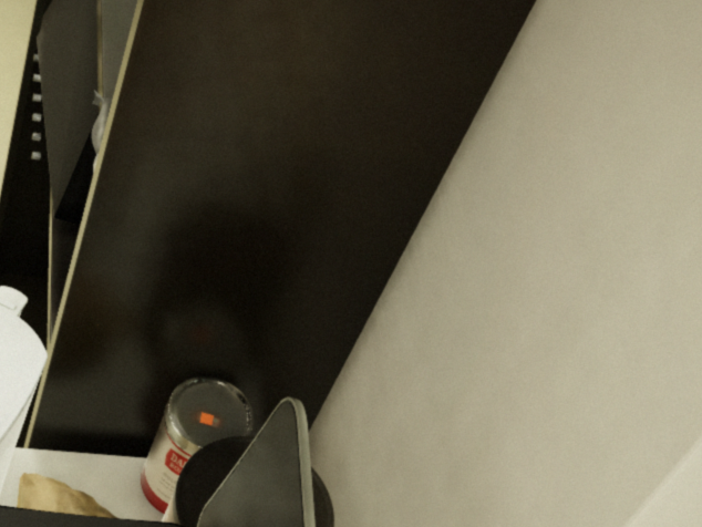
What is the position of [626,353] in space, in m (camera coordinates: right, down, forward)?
(0.183, 0.060, 0.892)

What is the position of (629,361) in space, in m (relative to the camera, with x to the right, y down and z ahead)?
(0.184, 0.065, 0.887)

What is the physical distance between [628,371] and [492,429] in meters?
0.213

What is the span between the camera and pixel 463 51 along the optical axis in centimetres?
109.6

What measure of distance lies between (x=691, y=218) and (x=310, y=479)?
0.291 metres

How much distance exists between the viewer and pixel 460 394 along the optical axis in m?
1.147

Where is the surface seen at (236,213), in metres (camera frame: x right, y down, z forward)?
(-0.106, -0.046, 1.208)

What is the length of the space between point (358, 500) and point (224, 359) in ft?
0.663

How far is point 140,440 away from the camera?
1471 millimetres

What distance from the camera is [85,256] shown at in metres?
1.224

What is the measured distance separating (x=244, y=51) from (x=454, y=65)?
0.588ft

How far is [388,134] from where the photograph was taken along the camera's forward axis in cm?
115.8

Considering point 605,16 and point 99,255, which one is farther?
point 99,255

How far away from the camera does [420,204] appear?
1233 mm

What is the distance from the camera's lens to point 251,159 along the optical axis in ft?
3.800

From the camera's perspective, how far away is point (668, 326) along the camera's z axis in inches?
33.34

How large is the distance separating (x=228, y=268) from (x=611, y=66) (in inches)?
18.15

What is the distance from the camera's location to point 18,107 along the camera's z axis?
2.214 m

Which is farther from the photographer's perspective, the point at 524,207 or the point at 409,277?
the point at 409,277

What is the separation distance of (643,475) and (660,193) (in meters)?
0.183

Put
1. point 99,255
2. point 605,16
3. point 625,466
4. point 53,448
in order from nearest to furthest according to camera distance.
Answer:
1. point 625,466
2. point 605,16
3. point 99,255
4. point 53,448

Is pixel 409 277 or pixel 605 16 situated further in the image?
pixel 409 277

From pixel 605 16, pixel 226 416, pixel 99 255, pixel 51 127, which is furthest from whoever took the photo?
pixel 51 127
